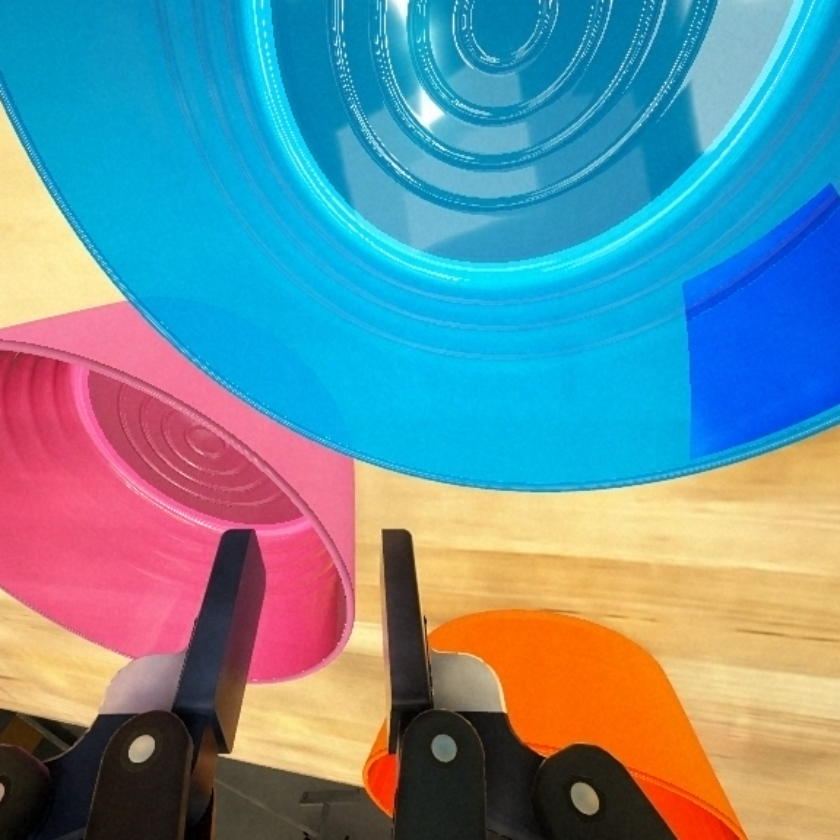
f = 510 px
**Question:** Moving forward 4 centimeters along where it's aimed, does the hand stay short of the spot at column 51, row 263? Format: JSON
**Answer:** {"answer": true}

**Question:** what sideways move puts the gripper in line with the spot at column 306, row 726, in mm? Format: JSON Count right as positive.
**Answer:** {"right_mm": -26}

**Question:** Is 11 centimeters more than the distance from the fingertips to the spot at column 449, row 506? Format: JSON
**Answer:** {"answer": true}

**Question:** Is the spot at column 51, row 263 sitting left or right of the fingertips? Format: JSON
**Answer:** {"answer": "left"}

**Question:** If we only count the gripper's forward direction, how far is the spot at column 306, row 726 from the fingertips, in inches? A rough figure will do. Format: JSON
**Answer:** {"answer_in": 2}

